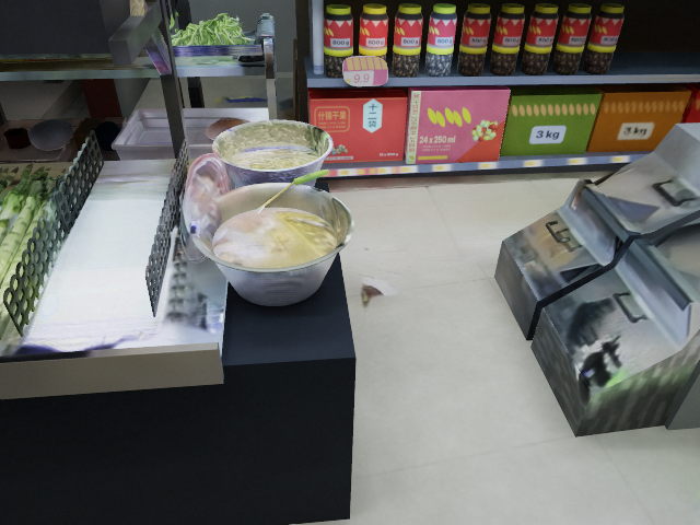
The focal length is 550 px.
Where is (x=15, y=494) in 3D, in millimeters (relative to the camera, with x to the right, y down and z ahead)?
(-776, 540, 1282)

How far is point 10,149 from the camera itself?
6.188 feet

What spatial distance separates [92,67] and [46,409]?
98.0cm

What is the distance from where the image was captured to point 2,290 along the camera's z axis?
1.15 m

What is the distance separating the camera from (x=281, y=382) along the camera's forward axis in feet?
3.77

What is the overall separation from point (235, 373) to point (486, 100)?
2.18m

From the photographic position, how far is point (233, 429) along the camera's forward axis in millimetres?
1225

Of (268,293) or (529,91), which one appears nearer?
(268,293)

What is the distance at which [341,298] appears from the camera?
127.8cm

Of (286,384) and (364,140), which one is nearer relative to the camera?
(286,384)

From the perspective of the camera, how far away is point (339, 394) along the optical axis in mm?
1193

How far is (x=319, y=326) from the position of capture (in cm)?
120.0

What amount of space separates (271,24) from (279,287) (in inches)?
39.94

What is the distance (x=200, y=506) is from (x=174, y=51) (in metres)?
1.23

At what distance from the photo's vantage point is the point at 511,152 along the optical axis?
9.970ft

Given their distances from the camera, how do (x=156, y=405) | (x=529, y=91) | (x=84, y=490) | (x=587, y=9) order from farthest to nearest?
(x=529, y=91), (x=587, y=9), (x=84, y=490), (x=156, y=405)

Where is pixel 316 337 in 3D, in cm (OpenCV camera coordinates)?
(-7.1, 15.9, 117.3)
